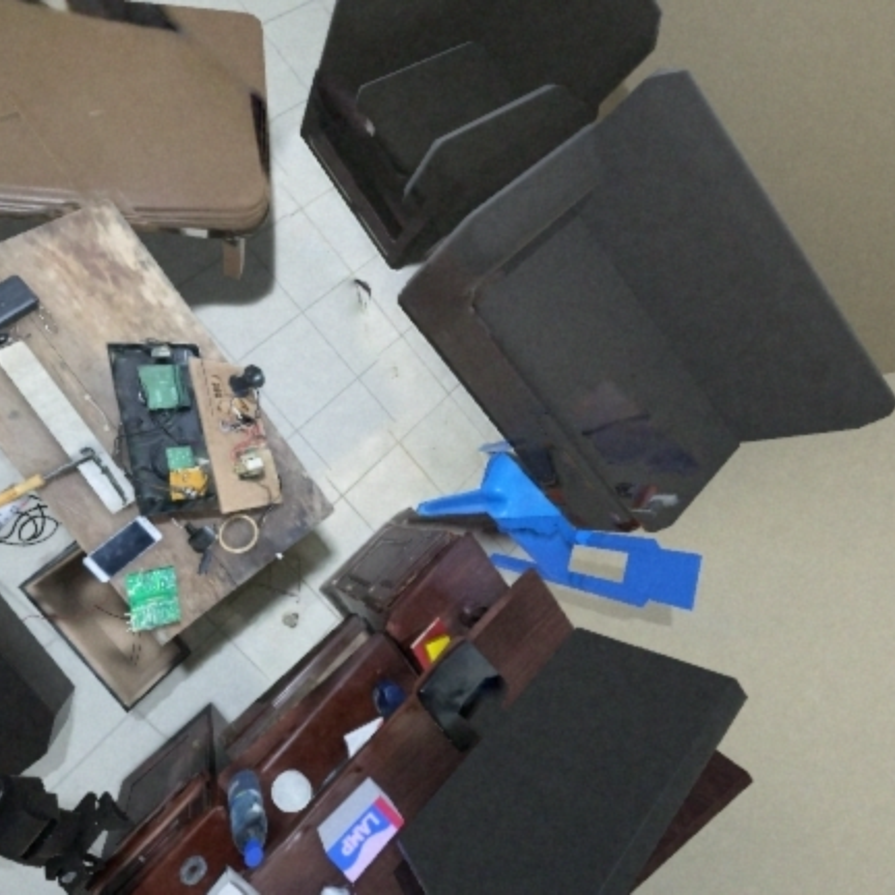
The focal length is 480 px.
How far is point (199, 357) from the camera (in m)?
1.14
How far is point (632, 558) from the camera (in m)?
1.35
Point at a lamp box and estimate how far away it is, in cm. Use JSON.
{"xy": [363, 817], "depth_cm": 84.6}
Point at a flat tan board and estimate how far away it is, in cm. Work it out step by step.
Location: (231, 384)
Edges: (225, 362), (251, 507)
Apparent size = √((251 - 225)² + (507 - 362)²) = 147 px
Physical size ≈ 35.1 cm
Depth = focal length × physical size / apparent size = 480 × 35.1 / 147 = 114.6 cm
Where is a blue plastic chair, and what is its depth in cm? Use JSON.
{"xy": [518, 500], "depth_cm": 153.3}
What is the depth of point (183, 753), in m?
1.29
